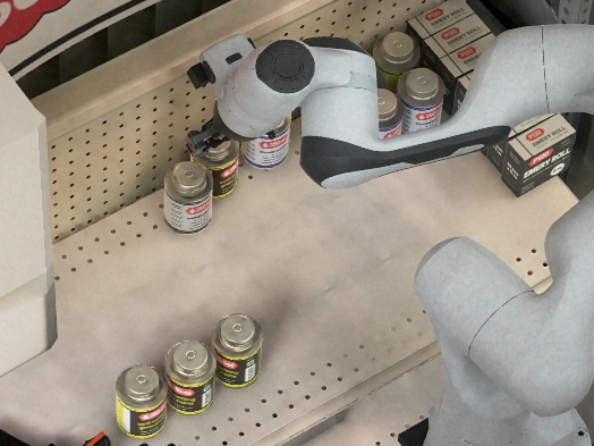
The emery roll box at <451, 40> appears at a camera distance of 3.93 metres.
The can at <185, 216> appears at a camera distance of 3.80 metres.
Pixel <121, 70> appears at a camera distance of 3.70 metres.
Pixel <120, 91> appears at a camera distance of 3.69 metres.
